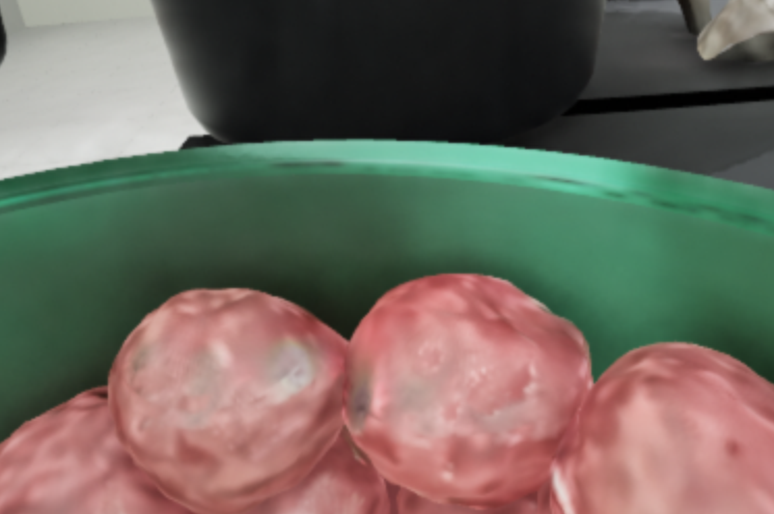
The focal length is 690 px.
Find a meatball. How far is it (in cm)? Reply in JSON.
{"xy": [262, 411], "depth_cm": 16.8}
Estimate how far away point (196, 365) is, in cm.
16.9
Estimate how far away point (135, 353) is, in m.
0.176
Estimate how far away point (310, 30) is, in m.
0.532
